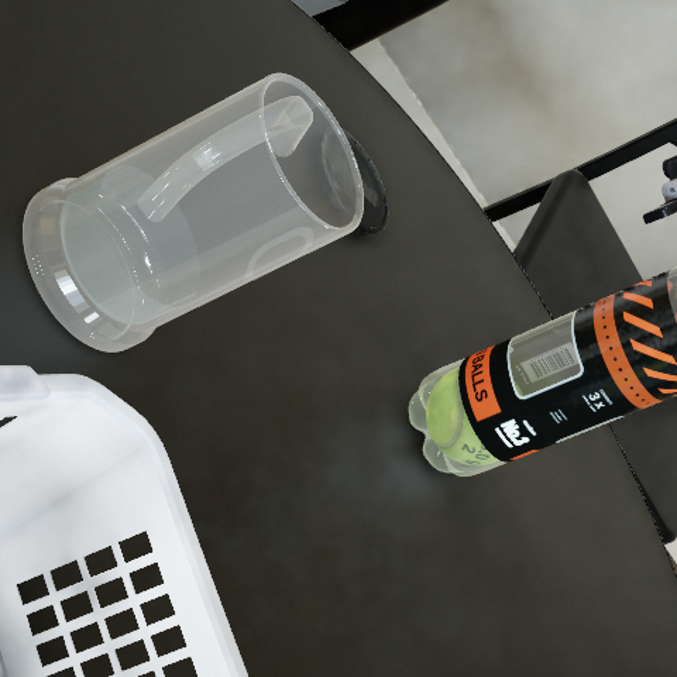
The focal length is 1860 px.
Find the distance between the tennis ball can at x=607, y=364 and the clear mug at x=98, y=244. (in cm) Answer: 36.5
check: width of the clear mug < 17cm? Answer: Yes.
Between the chair at x=580, y=234 and the white plastic basket at x=57, y=487, what's the distance, in cm? Answer: 182.8
What size is the clear mug along its longest edge, in cm? Answer: 17.2
Depth to the tennis ball can, please. (in cm) Answer: 113.7
Tell me how far into the scene the clear mug sits, measured from the camera. (in cm) Answer: 90.6
